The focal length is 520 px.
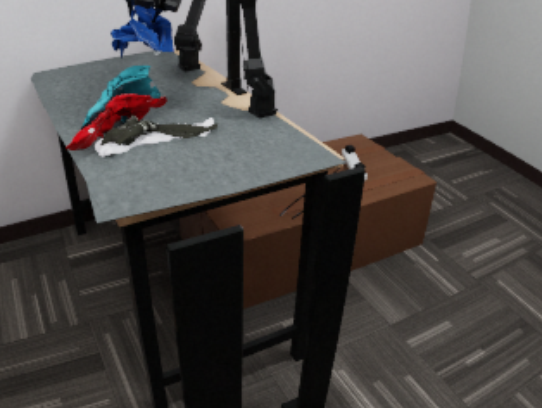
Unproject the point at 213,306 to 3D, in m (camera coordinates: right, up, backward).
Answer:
(-0.121, -0.219, -1.095)

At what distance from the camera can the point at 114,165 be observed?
1.258m

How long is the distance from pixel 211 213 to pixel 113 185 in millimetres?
723

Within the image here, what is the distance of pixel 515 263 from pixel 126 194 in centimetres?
179.7

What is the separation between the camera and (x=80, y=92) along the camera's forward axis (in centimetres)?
168.9

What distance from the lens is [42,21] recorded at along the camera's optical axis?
1.826 m

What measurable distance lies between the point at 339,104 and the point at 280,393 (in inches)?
65.40

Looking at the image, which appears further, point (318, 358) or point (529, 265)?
point (529, 265)

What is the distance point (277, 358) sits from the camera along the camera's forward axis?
173.2 cm

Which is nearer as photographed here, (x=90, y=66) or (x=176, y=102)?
(x=176, y=102)

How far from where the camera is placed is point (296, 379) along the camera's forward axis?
5.439ft

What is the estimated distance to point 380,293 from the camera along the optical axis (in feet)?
6.649

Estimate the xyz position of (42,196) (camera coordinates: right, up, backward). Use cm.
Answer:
(-102.1, 3.4, -219.2)

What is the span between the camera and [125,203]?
1115mm

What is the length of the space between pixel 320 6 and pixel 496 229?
54.21 inches

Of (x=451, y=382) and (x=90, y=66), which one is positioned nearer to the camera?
(x=451, y=382)

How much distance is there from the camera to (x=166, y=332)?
5.929 ft
